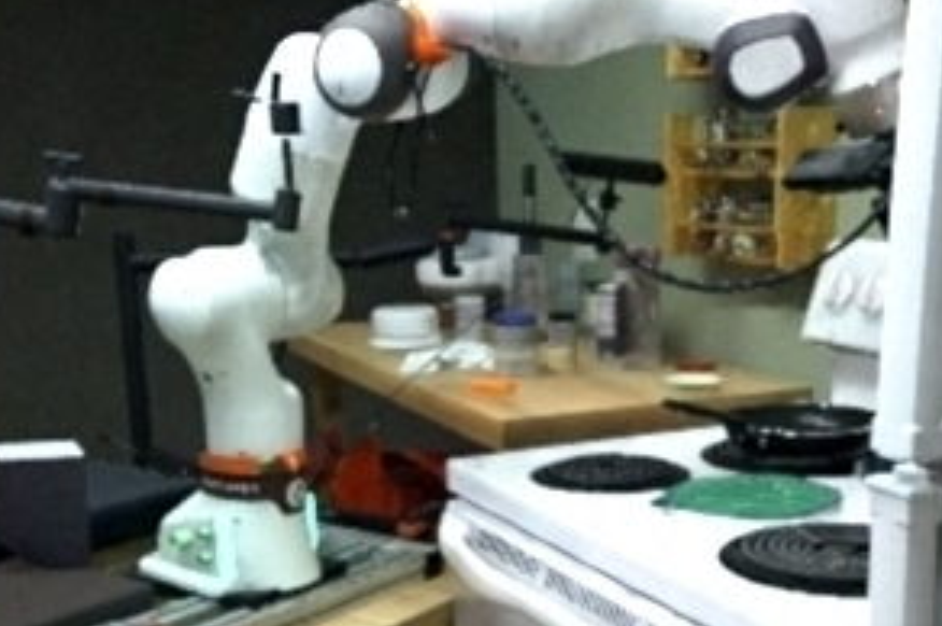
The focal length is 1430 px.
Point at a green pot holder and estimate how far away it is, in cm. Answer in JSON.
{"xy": [740, 488], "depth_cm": 158.0}
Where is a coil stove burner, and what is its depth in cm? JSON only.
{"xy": [840, 537], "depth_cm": 138.7}
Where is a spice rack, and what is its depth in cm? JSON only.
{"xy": [711, 211], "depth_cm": 230.9}
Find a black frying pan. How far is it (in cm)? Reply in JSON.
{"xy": [853, 424], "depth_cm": 183.2}
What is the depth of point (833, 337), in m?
1.910
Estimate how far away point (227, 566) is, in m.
1.632
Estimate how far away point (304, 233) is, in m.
1.557
